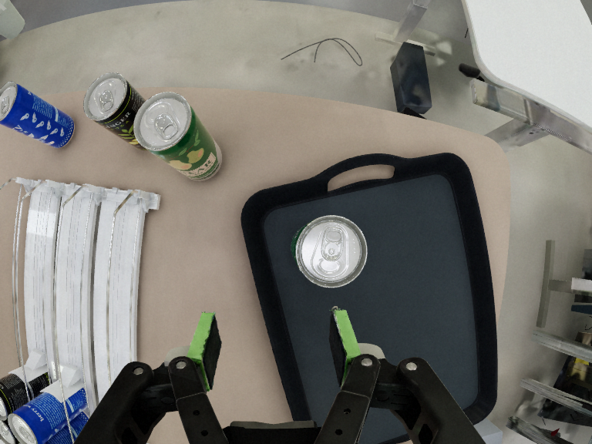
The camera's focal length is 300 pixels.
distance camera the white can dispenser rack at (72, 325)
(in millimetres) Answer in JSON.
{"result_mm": 310}
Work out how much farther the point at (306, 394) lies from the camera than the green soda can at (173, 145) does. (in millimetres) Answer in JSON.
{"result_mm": 115}
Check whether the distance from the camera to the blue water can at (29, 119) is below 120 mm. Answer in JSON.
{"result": false}
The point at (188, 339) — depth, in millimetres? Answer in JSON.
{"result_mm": 327}
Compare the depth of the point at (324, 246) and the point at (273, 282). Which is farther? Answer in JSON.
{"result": "point at (273, 282)"}
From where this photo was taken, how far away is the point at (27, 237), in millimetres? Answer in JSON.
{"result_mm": 313}
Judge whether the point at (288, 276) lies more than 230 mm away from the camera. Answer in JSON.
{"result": true}
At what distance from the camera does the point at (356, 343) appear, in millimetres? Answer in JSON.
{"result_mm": 125}
